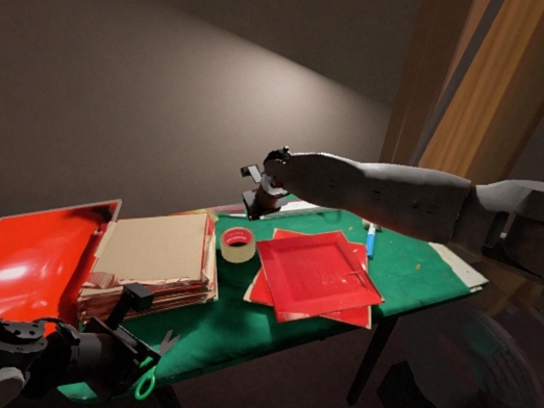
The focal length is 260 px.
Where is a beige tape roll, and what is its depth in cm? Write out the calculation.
Position in the image: (243, 255)
Endpoints: (235, 226), (239, 262)
Span in the image = sqrt((239 - 235)**2 + (262 - 226)**2) = 36 px
Actual span ~ 10.2 cm
Depth = focal length * actual span / span in the image = 260 * 10.2 / 36 = 73.7 cm
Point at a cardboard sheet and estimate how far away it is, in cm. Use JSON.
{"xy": [128, 246], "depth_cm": 61.2}
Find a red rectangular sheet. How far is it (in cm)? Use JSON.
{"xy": [254, 295], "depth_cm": 57.7}
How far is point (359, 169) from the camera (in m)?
0.416
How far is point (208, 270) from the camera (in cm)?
54.7
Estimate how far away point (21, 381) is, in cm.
23.8
